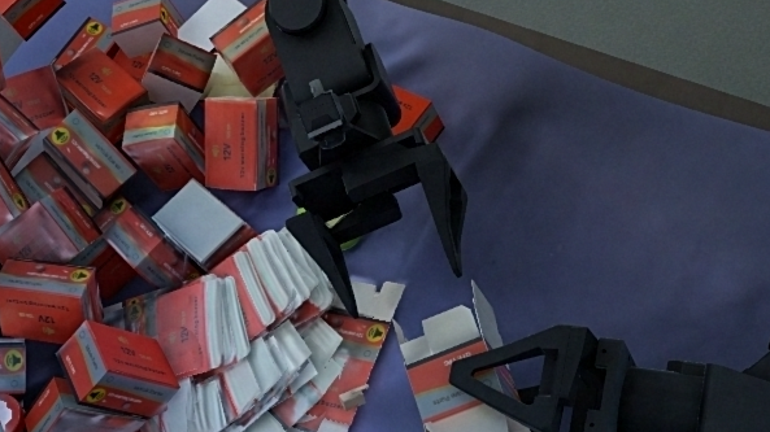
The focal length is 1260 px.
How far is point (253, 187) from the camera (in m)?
1.11
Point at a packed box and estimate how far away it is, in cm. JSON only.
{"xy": [143, 374], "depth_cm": 101.5}
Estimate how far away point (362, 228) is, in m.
0.93
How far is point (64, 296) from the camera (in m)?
1.05
